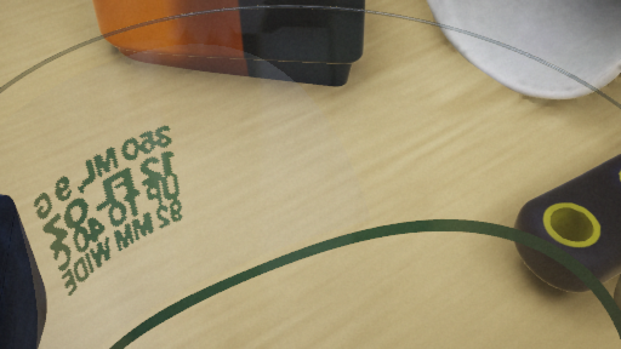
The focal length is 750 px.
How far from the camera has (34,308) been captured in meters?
0.096

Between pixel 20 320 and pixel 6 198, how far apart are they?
1.5 centimetres

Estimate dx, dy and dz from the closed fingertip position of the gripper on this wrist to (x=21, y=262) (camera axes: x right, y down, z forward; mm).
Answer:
(-38, 8, -11)

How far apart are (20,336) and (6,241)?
0.012m

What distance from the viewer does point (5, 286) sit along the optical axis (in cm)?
8.6

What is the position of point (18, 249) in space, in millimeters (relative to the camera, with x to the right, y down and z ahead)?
(-36, 9, 92)

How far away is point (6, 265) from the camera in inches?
3.43

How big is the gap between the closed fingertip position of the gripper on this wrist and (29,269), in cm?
4.0

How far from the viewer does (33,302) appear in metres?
0.096

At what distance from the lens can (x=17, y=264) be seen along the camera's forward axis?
91 millimetres

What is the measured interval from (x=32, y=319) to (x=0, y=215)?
0.016 m

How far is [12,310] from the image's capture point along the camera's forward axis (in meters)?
0.088

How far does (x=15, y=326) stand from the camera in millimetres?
88

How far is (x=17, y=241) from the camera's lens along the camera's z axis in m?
0.092

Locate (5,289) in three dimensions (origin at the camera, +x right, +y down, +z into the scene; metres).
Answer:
(-0.035, 0.013, 0.086)

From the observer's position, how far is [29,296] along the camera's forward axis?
0.095 m

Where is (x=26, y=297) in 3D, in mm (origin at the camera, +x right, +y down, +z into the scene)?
(-35, 15, 93)
